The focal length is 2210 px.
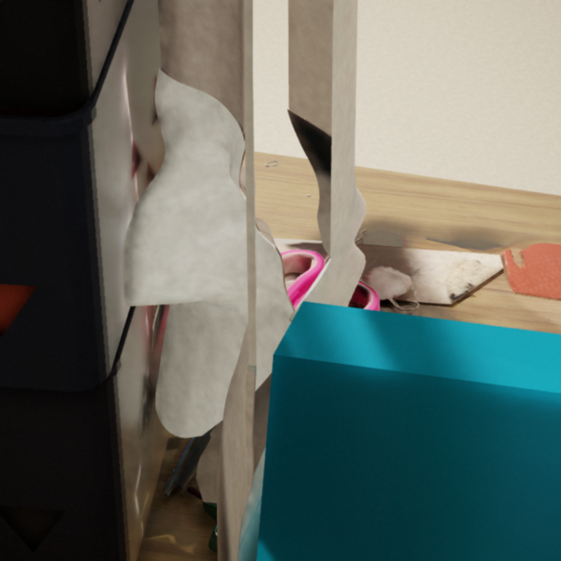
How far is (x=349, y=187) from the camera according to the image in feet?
2.67

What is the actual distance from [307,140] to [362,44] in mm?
1982

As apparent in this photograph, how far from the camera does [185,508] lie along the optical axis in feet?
3.31

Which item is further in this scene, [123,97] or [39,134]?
[123,97]

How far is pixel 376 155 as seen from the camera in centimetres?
261.4

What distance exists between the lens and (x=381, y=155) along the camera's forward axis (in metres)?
2.61

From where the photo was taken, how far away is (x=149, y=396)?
1.00 metres

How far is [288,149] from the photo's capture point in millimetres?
2628

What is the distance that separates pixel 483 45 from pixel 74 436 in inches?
77.92

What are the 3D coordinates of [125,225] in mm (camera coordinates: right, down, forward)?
(-63, -22, 895)

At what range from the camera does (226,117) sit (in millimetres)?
860

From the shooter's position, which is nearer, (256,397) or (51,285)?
(51,285)

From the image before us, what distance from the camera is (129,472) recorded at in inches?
37.18

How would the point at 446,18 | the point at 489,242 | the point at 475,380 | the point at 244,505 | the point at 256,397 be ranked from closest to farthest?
the point at 475,380
the point at 244,505
the point at 256,397
the point at 489,242
the point at 446,18

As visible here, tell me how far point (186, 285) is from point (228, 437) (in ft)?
0.25

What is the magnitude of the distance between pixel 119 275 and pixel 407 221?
1.082ft

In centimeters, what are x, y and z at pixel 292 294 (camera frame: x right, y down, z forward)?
(0.6, 0.7, 111.6)

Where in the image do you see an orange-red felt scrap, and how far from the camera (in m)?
(539, 278), 1.144 m
